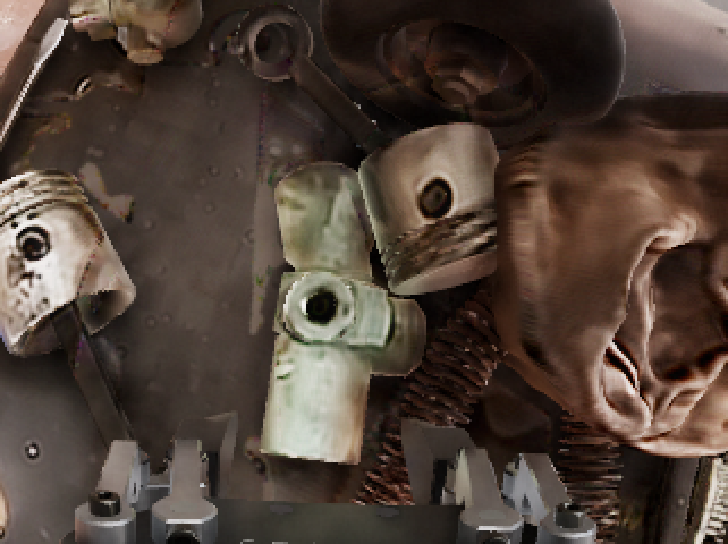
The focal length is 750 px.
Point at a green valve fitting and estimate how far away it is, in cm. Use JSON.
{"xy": [366, 338], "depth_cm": 24.9}
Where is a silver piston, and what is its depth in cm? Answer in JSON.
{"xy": [39, 304], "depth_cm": 23.5}
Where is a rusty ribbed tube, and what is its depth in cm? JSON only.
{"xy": [447, 363], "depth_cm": 25.3}
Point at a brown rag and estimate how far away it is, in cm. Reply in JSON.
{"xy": [701, 227], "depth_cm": 19.0}
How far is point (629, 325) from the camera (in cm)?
19.5
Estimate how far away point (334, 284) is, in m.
0.246
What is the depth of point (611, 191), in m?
0.190
